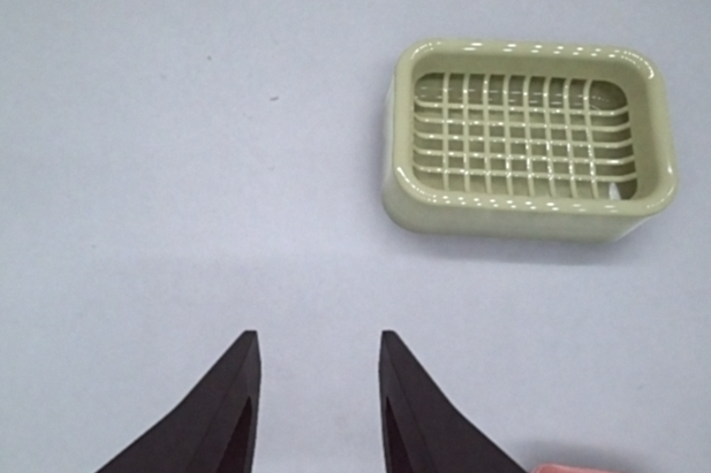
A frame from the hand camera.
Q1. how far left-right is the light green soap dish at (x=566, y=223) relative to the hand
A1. Right: 11 centimetres

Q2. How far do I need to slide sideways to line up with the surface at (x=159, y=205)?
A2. Left: 8 centimetres

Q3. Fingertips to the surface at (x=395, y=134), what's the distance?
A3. ~12 centimetres

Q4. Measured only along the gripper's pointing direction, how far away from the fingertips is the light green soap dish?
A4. ~10 centimetres

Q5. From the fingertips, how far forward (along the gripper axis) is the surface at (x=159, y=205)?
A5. ~12 centimetres

